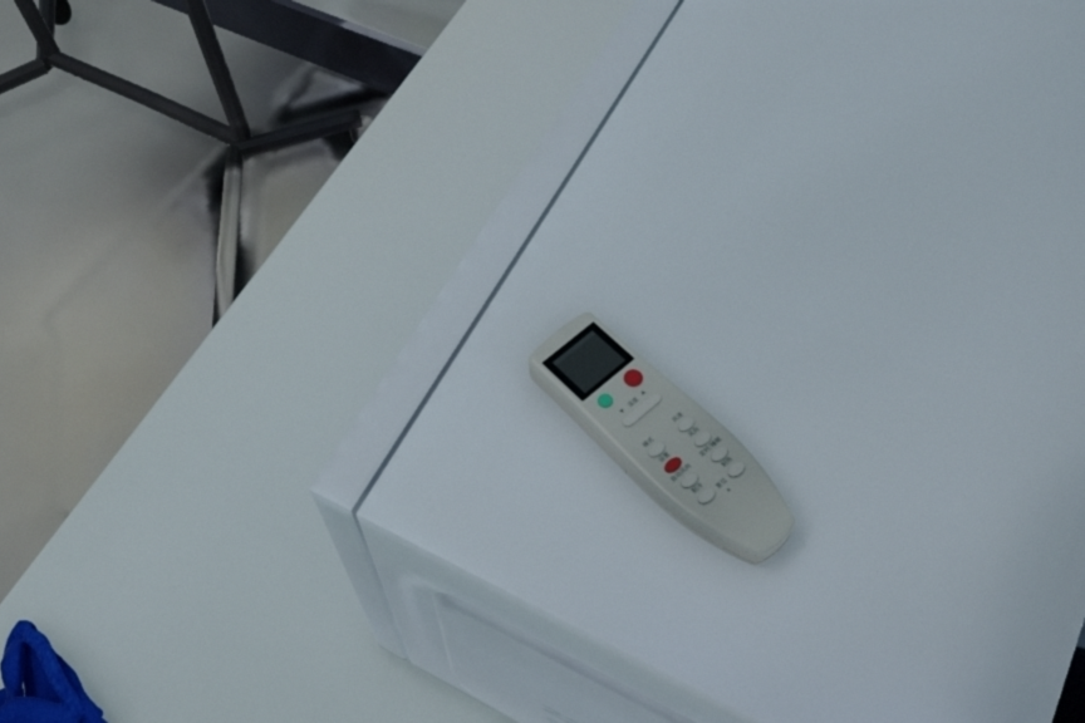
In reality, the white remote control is 4.2 cm wide.
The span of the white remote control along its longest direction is 13.0 cm.
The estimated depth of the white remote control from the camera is 45.1 cm.
